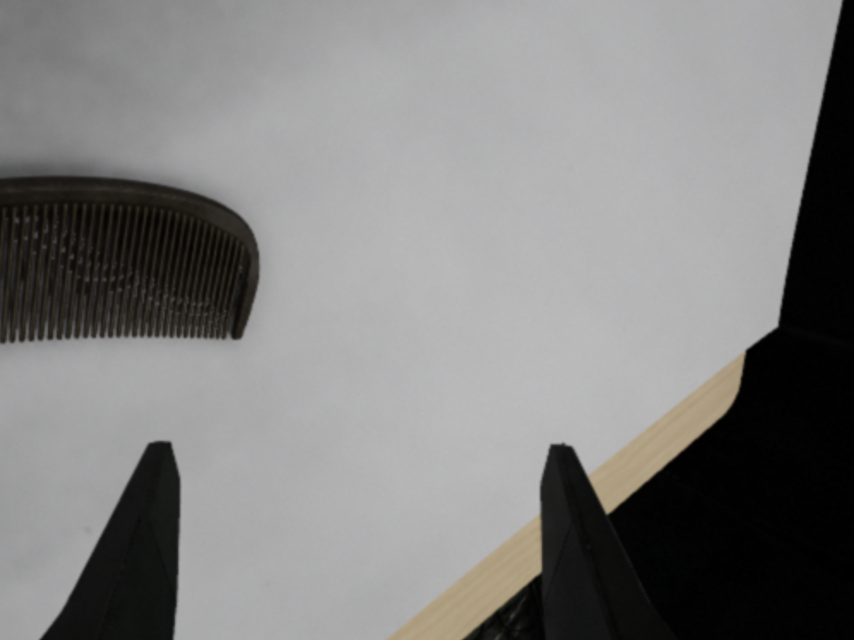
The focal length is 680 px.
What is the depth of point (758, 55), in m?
0.39
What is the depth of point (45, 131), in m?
0.19
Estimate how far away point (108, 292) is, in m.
0.21
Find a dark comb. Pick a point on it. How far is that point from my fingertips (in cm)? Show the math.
Where the fingertips would meet: pixel (362, 492), depth ≈ 11.6 cm
Dark comb: pixel (141, 222), depth ≈ 20.9 cm
Forward = object depth - fingertip depth = 20.9 - 11.6 = 9.3 cm
Right of the fingertips ≈ -6.8 cm
Down from the fingertips ≈ -6.0 cm
Distance = sqrt(forward^2 + right^2 + down^2) = sqrt(9.3^2 + (-6.8)^2 + (-6.0)^2) = 13.0 cm
